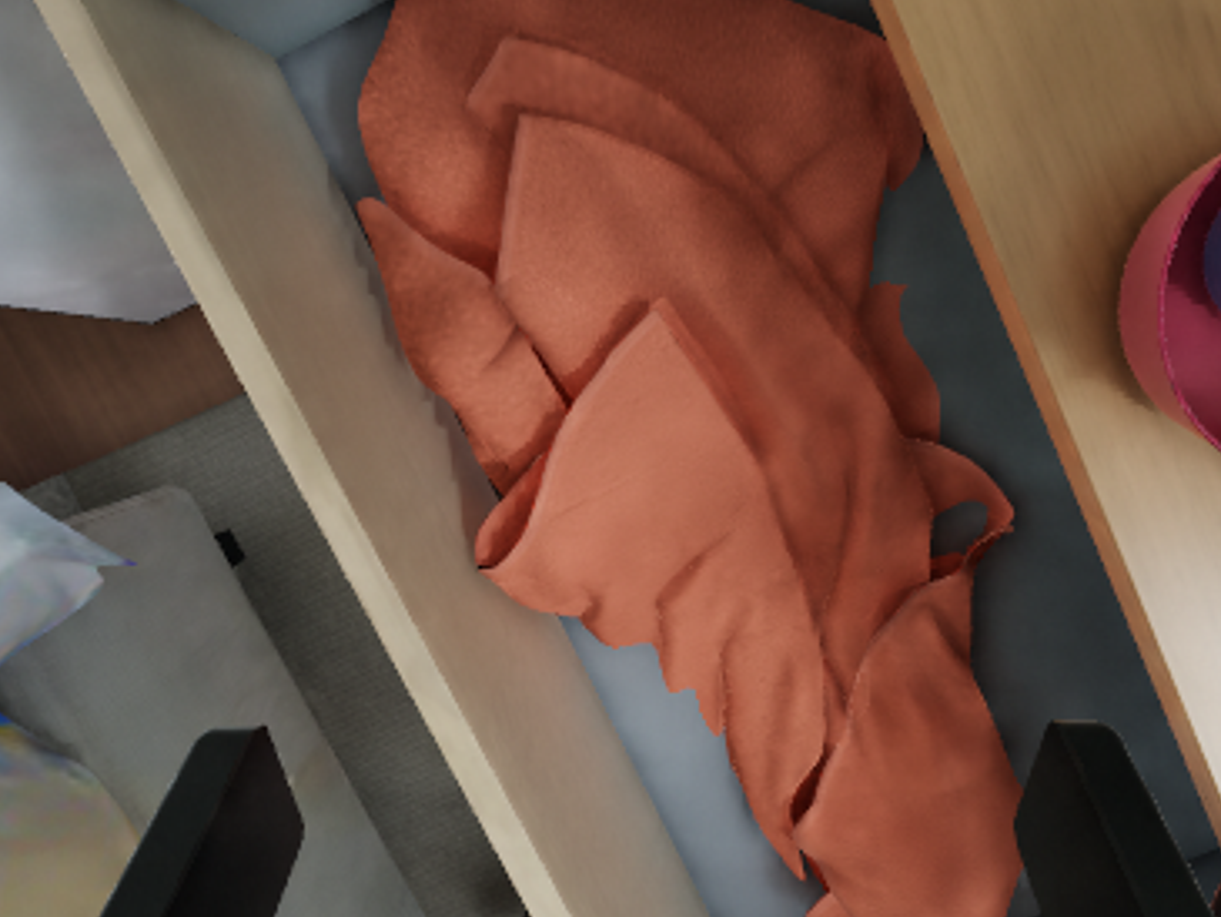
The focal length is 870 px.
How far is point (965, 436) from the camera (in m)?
0.548
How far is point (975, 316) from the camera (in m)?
0.535
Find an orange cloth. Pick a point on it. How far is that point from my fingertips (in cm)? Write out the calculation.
Where the fingertips would meet: at (658, 686), depth: about 11.3 cm
Orange cloth: at (613, 336), depth: about 48.1 cm
Ahead = object depth - fingertip depth = 48.1 - 11.3 = 36.8 cm
Right of the fingertips: about -2.8 cm
Down from the fingertips: about -9.5 cm
Total distance = sqrt(ahead^2 + right^2 + down^2) = sqrt(36.8^2 + (-2.8)^2 + (-9.5)^2) = 38.1 cm
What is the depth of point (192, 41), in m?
0.424
